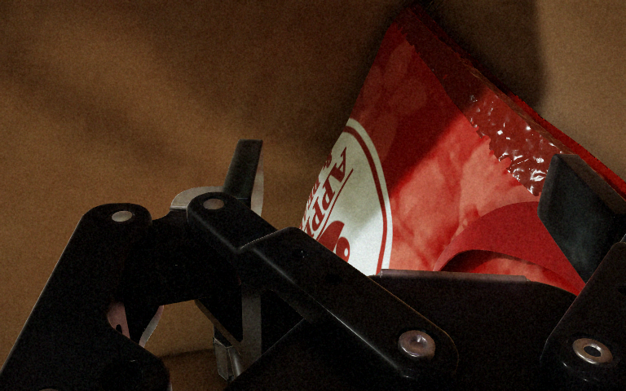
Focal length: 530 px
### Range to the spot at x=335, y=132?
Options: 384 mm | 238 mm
384 mm

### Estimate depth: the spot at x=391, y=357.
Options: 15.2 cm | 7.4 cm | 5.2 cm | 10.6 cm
7.4 cm

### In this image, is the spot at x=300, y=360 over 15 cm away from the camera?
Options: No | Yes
No

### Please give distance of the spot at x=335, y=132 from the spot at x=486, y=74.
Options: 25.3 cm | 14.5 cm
14.5 cm

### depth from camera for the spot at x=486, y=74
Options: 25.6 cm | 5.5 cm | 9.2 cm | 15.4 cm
25.6 cm

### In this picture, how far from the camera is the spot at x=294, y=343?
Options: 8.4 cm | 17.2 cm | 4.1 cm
8.4 cm

